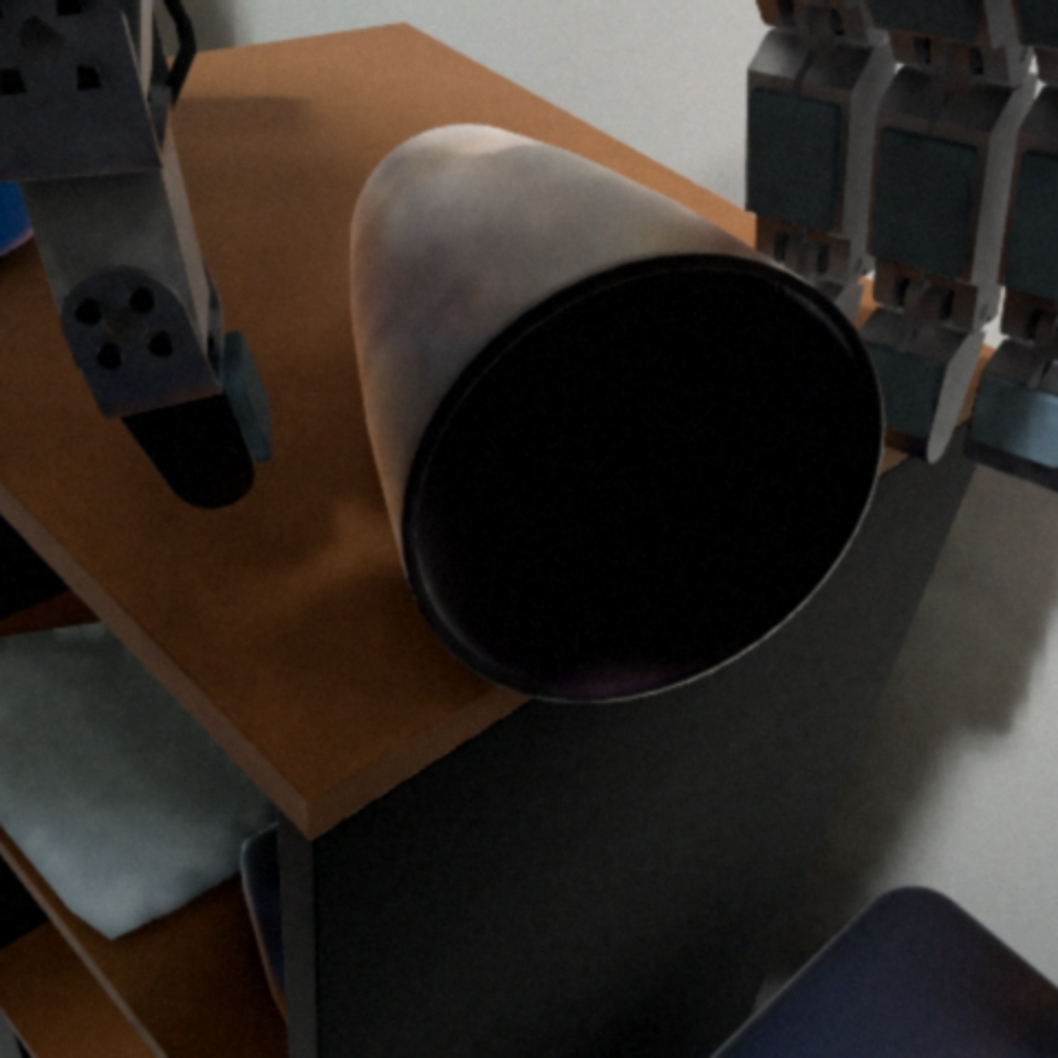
Operator: How wide does the white cup measure?
a) 10 centimeters b) 21 centimeters c) 42 centimeters
Robot: a)
